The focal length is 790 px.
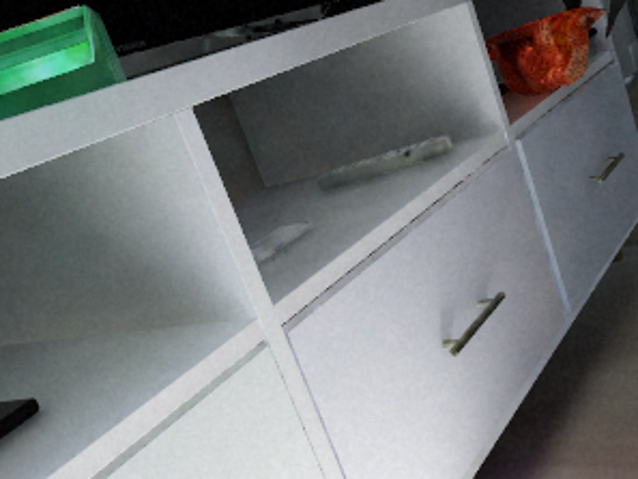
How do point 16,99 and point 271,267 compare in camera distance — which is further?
point 271,267

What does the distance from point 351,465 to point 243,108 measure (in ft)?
2.375

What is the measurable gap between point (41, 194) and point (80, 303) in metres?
0.112

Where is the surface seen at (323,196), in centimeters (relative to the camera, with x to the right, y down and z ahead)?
(0.6, -5.7, 105.1)

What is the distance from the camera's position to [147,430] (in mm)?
549

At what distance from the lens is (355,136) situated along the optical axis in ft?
3.852

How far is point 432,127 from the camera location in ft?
3.588

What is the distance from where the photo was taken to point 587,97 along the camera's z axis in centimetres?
126.9

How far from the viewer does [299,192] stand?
115.2 centimetres

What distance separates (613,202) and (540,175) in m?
0.287

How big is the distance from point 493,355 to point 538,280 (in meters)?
0.172

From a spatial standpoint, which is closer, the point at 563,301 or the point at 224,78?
the point at 224,78

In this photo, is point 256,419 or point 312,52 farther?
point 312,52

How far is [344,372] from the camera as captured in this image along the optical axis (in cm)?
70.9

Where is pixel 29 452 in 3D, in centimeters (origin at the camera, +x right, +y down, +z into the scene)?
(-19.3, 14.2, 54.4)

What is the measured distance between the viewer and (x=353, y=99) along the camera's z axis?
115.1 centimetres

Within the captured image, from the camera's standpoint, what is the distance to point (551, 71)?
1.187 metres
